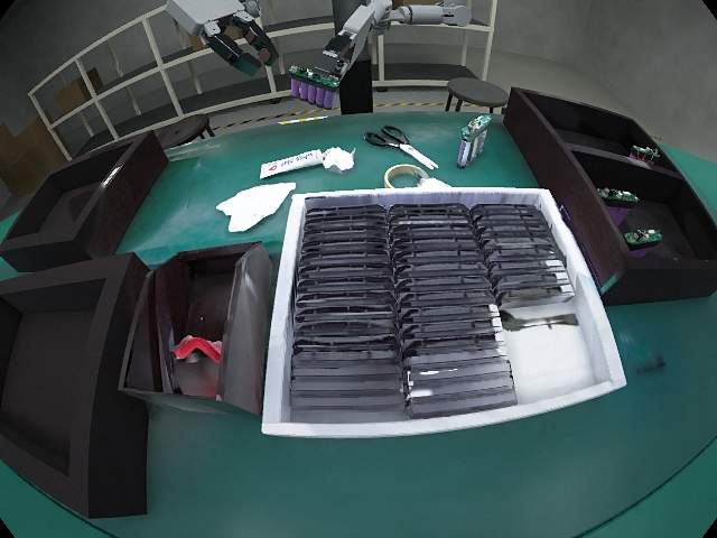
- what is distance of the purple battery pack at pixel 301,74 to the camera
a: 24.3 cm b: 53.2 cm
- b
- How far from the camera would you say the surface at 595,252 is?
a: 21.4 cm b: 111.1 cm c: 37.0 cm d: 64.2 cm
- c
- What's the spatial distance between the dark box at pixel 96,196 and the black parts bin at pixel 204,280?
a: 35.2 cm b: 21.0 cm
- a
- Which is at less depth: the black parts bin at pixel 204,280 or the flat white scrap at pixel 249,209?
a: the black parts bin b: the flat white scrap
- a
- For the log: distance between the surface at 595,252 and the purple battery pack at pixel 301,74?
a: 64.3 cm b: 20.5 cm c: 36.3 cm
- a
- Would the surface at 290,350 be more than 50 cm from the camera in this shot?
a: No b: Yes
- a
